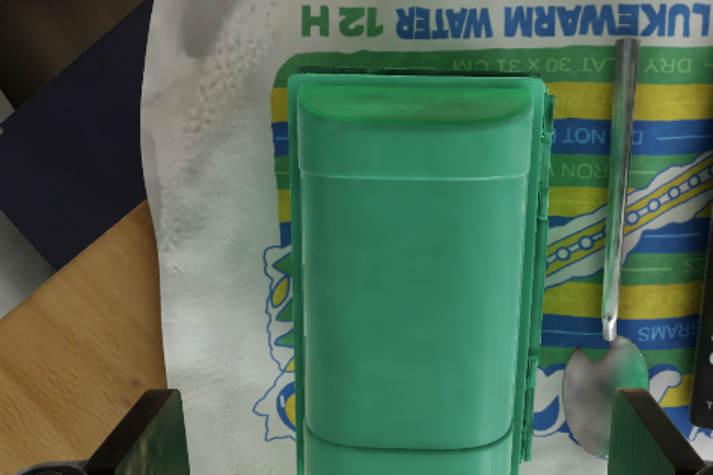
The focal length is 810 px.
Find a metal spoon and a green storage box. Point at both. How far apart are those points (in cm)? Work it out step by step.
Metal spoon: pixel (582, 410), depth ≈ 33.5 cm
Green storage box: pixel (427, 311), depth ≈ 23.2 cm
Gap in the image plane ≈ 7.8 cm
Depth gap = 33.5 - 23.2 = 10.3 cm
Distance = √(gap in the image plane² + depth gap²) = √(7.8² + 10.3²) = 12.9 cm
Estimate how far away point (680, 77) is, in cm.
30.2
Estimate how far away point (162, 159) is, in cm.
31.7
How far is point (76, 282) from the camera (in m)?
0.341
